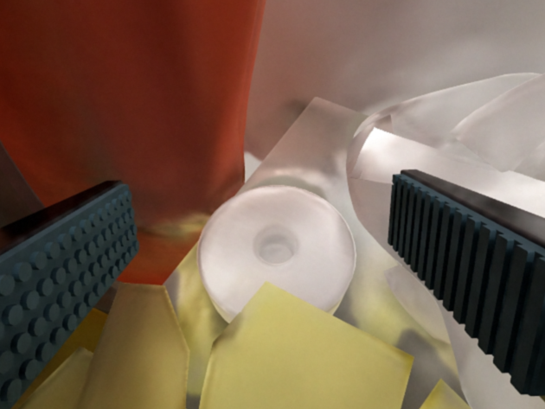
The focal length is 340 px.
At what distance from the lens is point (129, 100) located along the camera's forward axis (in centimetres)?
11.2

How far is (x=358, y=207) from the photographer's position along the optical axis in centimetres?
12.0

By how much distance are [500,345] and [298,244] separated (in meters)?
0.080

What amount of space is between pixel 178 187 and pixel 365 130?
3.65 inches

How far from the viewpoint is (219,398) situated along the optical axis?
0.104 metres

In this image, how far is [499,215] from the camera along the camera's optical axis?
0.061 metres

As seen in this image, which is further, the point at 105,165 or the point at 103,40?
the point at 105,165

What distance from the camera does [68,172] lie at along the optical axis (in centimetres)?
14.1

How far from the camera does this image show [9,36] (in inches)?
3.50

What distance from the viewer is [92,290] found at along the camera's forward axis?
78mm

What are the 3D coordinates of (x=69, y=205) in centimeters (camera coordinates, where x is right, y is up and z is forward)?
(-4.6, 0.0, 7.7)

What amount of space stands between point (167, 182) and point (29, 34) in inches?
3.19

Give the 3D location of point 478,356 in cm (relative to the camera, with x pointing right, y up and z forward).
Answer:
(5.8, -4.3, 9.6)

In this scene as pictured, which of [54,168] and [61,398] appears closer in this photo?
[61,398]

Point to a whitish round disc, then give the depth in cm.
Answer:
(250, 233), 13.3 cm

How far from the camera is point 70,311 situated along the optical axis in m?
0.069

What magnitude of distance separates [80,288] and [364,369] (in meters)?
0.084

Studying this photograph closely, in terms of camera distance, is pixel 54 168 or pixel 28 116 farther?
pixel 54 168
